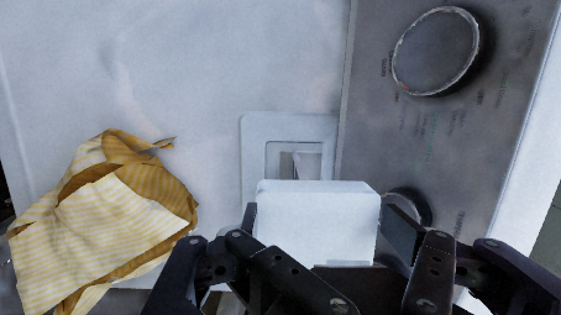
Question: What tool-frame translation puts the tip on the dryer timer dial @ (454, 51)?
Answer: 10.8 cm to the right / 11.3 cm up / 3.8 cm forward

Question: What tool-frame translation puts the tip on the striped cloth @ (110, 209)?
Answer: 22.1 cm to the left / 4.6 cm down / 9.3 cm forward

